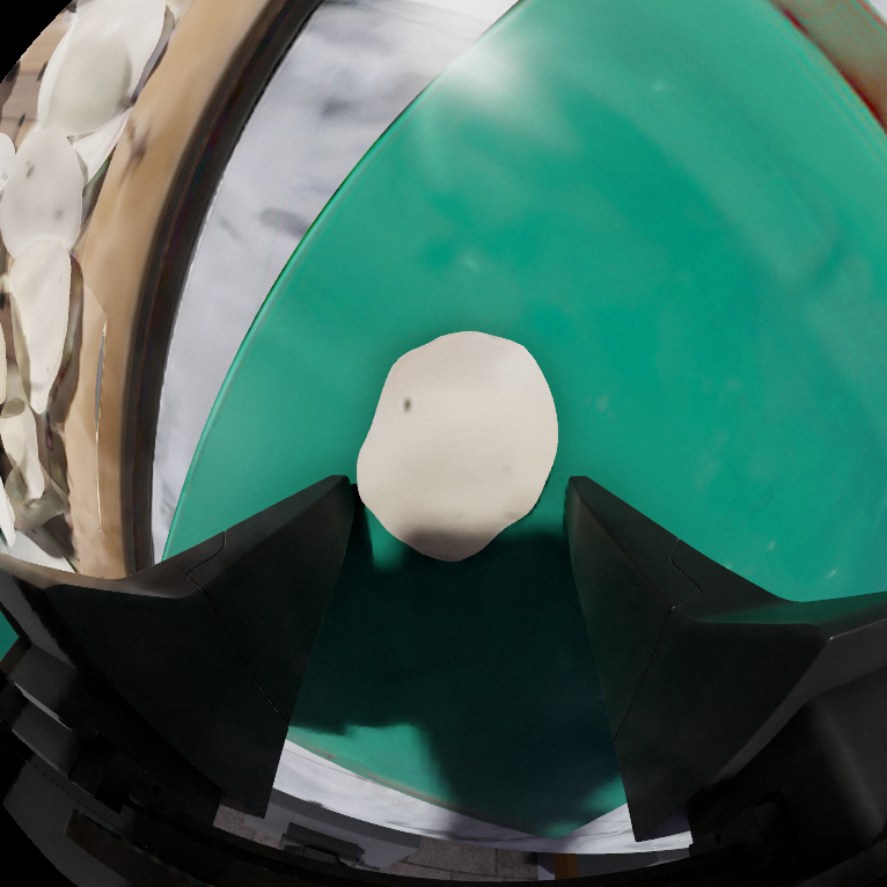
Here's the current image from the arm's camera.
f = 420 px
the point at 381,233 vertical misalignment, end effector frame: Up 2 inches
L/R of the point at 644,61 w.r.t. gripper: Right
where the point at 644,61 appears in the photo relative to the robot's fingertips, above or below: Above
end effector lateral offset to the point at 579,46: Right 1 inch
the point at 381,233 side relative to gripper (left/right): Left
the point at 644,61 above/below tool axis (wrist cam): Up 4 inches
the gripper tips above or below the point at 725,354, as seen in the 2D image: Below
